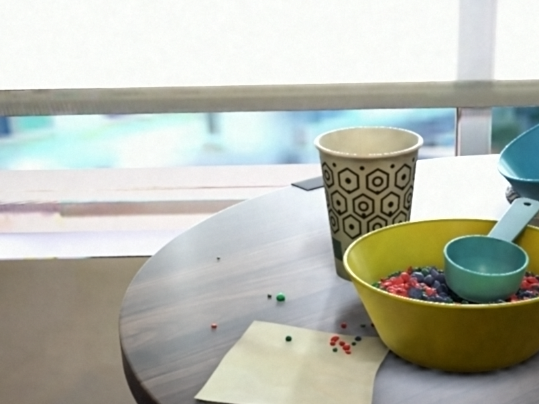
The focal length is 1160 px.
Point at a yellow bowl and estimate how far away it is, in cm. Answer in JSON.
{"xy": [373, 257], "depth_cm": 88.7}
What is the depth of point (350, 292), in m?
0.961
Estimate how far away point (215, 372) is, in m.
0.826
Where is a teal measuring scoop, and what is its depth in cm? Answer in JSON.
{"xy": [493, 268], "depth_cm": 87.8}
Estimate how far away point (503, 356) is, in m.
0.808
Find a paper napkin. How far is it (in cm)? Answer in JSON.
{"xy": [283, 384], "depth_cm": 80.7}
